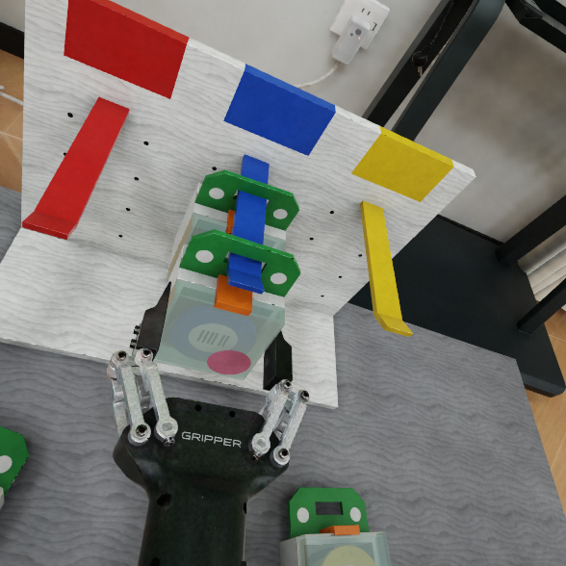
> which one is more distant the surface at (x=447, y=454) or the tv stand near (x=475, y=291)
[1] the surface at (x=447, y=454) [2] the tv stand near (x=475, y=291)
[2]
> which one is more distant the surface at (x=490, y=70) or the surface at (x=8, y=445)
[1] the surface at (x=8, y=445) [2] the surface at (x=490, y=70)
[2]
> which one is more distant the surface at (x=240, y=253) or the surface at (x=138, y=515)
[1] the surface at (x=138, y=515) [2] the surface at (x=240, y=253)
[1]
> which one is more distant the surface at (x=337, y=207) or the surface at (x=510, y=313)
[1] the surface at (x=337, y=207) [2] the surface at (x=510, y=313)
[2]
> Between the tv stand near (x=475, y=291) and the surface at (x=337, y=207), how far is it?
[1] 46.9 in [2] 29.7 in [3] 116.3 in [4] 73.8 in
[2]
